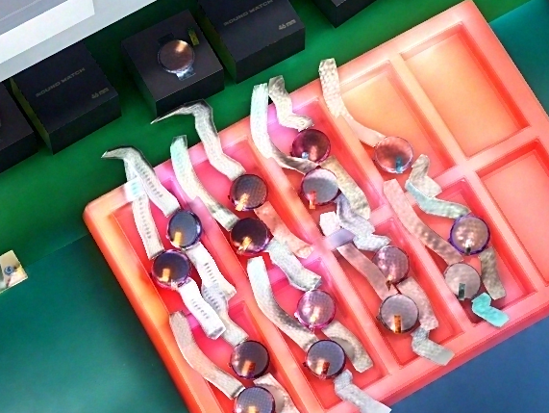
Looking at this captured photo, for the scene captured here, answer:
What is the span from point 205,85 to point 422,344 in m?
0.405

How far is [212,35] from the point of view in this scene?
272.4cm

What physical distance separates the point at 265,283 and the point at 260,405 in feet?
0.469

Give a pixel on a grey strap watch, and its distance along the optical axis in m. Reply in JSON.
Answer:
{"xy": [476, 229], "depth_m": 2.641}

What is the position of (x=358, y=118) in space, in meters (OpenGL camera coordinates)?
(0.099, 0.104, -2.708)

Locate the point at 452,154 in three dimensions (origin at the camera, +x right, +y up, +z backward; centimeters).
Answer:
(20.8, 6.1, -266.7)

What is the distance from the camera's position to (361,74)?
106.68 inches

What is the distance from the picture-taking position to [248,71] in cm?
272.3

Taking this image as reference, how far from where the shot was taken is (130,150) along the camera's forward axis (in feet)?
8.754

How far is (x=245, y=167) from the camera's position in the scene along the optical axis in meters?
2.685

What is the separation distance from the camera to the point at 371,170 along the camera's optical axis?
8.726 ft

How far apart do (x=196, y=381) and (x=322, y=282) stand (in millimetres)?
187

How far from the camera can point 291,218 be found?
2.651 meters

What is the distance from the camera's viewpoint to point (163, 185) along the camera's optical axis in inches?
104.78

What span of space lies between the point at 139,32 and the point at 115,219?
229 millimetres
